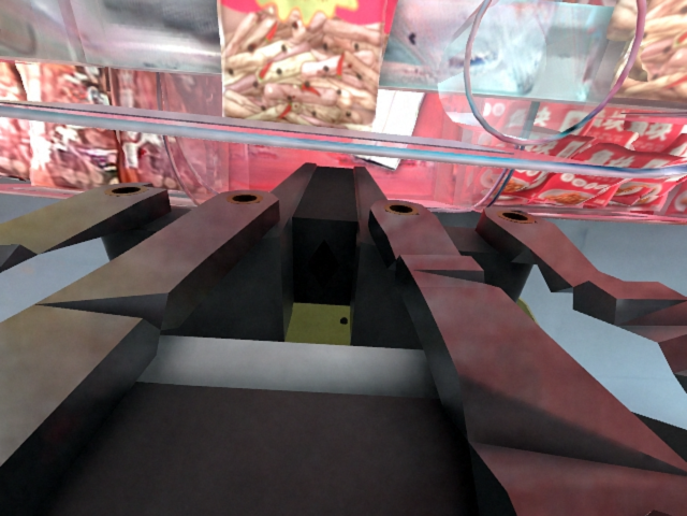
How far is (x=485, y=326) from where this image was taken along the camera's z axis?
2.3 cm

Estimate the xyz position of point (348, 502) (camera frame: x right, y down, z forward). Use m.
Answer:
(0.000, 0.014, 0.016)

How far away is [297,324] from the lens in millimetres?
462

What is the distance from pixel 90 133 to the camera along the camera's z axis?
0.847 feet

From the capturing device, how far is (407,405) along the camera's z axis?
22mm

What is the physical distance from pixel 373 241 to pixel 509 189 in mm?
325

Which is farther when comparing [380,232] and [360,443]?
[380,232]

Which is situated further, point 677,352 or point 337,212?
point 337,212

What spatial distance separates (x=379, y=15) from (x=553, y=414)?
0.162 m

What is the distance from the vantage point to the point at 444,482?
0.057 ft

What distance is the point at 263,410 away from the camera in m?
0.021

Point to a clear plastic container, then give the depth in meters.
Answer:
(558, 55), 0.117 meters

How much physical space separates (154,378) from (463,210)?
0.902ft

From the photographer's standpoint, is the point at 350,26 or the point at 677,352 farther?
the point at 350,26

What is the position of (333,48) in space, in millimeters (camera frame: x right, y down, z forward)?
(-5, -95, 130)

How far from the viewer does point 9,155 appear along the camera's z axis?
0.875ft

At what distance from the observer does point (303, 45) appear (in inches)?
5.16
